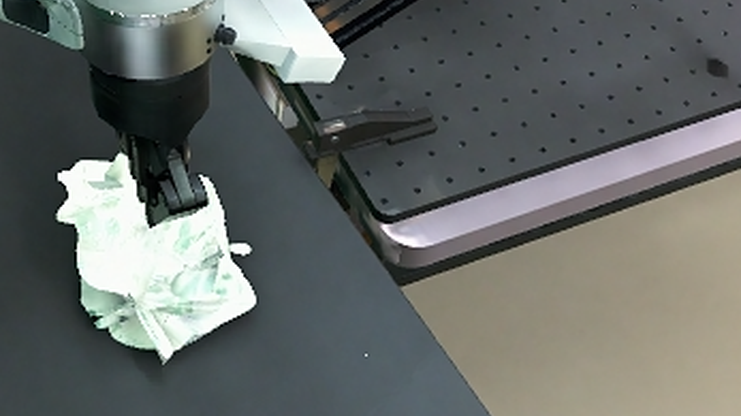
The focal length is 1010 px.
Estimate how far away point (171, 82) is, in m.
0.57
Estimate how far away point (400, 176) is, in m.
0.82
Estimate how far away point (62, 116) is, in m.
0.84
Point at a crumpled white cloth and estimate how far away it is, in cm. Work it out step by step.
Position in the image: (156, 293)
Opposite edges: (81, 286), (219, 203)
Size in the image = √((219 − 81)² + (286 − 203)²) = 161 px
Physical size ≈ 11.8 cm
Depth = focal length × physical size / size in the image = 1010 × 11.8 / 161 = 74.0 cm
